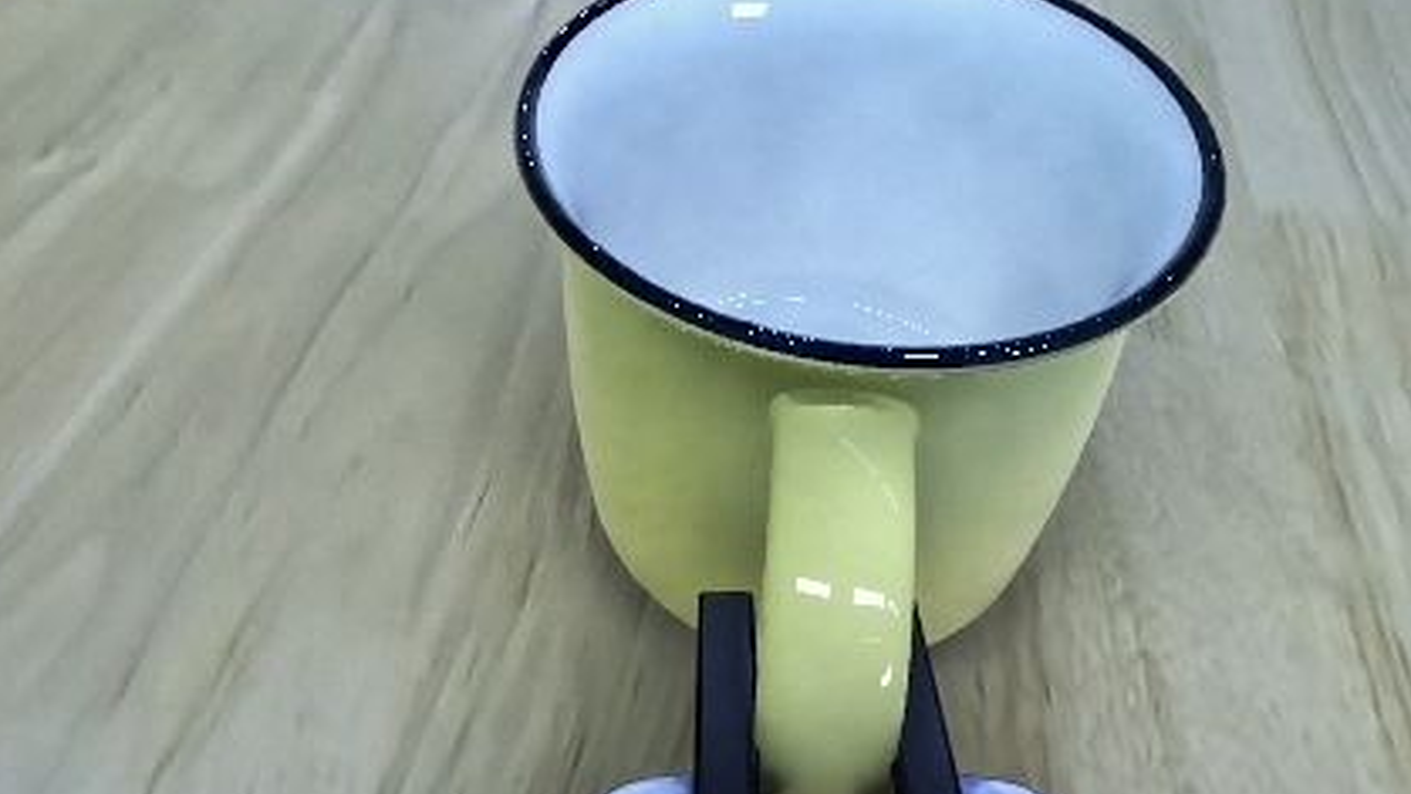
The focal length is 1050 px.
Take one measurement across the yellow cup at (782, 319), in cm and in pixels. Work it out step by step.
Actual size ≈ 8.9 cm
Edges: (513, 156), (1062, 489)
Apparent size = √((1062 - 513)² + (489 - 156)²) = 642 px
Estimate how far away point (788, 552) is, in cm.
11.0
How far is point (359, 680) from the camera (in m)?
0.18
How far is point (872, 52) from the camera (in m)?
0.18
